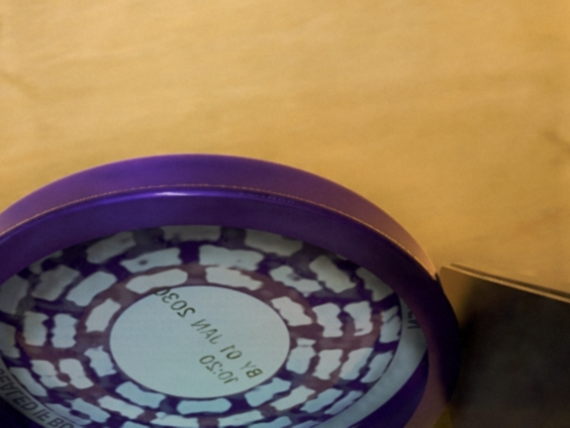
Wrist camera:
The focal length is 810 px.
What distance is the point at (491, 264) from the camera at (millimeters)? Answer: 143 millimetres
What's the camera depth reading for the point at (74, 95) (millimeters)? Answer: 145 millimetres
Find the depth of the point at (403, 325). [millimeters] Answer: 108 millimetres
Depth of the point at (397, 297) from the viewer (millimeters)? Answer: 104 millimetres
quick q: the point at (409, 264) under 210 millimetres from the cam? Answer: yes
